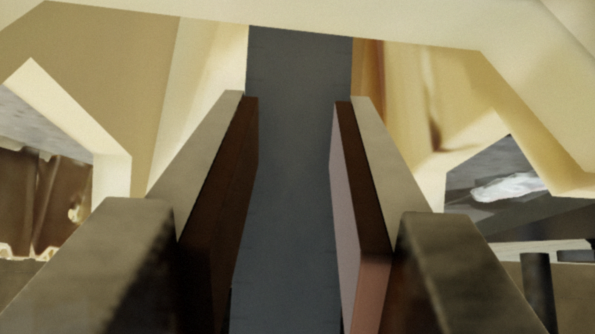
distance from camera to point (299, 259) in centimetres?
Maybe 12.1 cm.
Can you tell how far the crumpled white plastic bag @ (528, 180) is from the camera in centimetres?
Looks like 60.4 cm.
Depth reading at point (182, 111) in centimetres?
I'd estimate 12.8 cm.
Is it point (132, 131) or point (340, 103) that's farther from the camera?
Point (132, 131), by depth.
